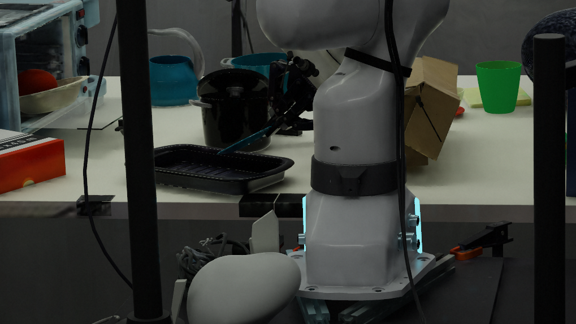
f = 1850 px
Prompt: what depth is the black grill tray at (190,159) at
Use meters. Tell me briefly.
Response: Estimated at 2.86 meters.

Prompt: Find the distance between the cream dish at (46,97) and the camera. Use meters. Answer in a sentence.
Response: I'd say 3.02 meters.

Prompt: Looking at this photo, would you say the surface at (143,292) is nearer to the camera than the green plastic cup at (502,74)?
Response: yep

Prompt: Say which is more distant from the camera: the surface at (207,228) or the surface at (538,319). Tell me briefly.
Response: The surface at (207,228).

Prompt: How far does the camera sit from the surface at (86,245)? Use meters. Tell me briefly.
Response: Around 3.93 meters.

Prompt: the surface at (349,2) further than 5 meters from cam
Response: nope

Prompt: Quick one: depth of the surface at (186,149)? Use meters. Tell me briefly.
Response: 2.86 meters from the camera.

